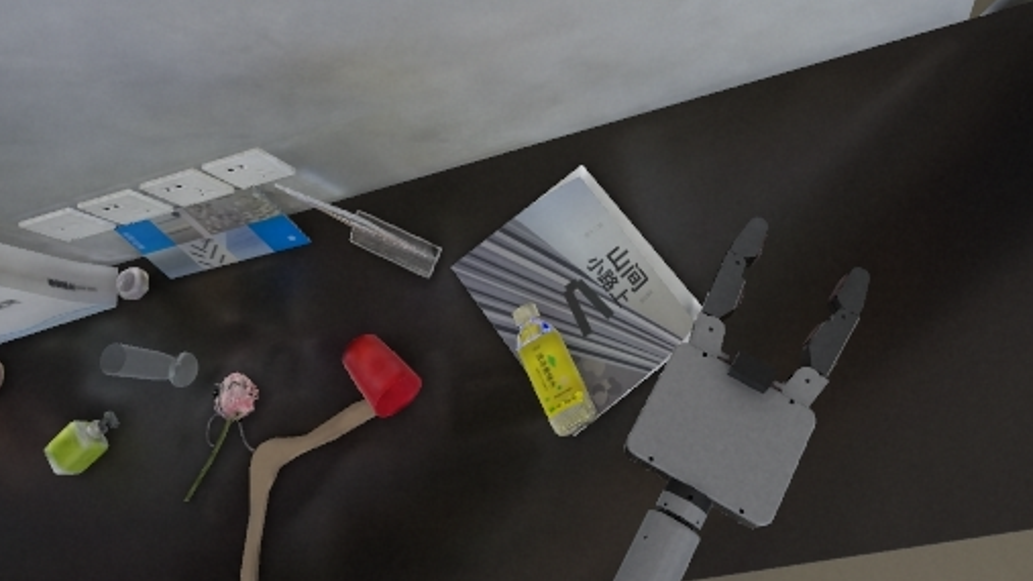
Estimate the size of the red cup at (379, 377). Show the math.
Real span ≈ 11.6 cm
Endpoints: (348, 346), (407, 405)
Span in pixels = √((407 - 348)² + (405 - 346)²) = 83 px
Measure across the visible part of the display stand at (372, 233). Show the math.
Real span ≈ 23.6 cm
Endpoints: (285, 192), (435, 263)
Span in pixels = √((435 - 285)² + (263 - 192)²) = 166 px
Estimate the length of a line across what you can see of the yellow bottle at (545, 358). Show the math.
Real span ≈ 15.5 cm
Endpoints: (527, 320), (579, 429)
Span in pixels = √((579 - 527)² + (429 - 320)²) = 121 px
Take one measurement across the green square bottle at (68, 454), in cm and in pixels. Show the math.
Real span ≈ 7.3 cm
Endpoints: (53, 470), (89, 434)
Span in pixels = √((89 - 53)² + (470 - 434)²) = 51 px
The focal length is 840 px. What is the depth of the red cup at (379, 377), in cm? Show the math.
Depth = focal length · real span / span in pixels = 840 · 11.6 / 83 = 117.4 cm
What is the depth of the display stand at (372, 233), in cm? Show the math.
Depth = focal length · real span / span in pixels = 840 · 23.6 / 166 = 119.4 cm
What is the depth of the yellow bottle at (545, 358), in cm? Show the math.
Depth = focal length · real span / span in pixels = 840 · 15.5 / 121 = 107.6 cm
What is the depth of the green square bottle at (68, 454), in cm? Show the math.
Depth = focal length · real span / span in pixels = 840 · 7.3 / 51 = 120.2 cm
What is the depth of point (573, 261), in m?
1.136
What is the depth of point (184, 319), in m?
1.315
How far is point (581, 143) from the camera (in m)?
1.191
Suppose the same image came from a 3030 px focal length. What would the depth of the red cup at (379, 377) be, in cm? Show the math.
Depth = focal length · real span / span in pixels = 3030 · 11.6 / 83 = 423.5 cm
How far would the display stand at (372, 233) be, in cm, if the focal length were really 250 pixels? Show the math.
Depth = focal length · real span / span in pixels = 250 · 23.6 / 166 = 35.5 cm
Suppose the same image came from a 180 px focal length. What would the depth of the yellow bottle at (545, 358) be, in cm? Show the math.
Depth = focal length · real span / span in pixels = 180 · 15.5 / 121 = 23.1 cm
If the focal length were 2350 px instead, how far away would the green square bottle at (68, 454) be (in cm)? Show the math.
Depth = focal length · real span / span in pixels = 2350 · 7.3 / 51 = 336.4 cm
